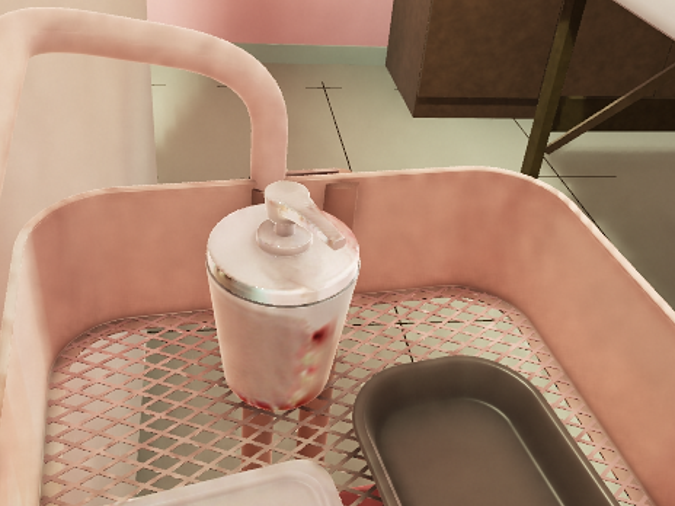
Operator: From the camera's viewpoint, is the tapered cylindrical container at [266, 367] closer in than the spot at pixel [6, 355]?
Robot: No.
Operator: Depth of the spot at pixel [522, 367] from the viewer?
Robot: 1.444 meters.
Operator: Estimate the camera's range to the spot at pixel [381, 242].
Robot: 0.451 meters.
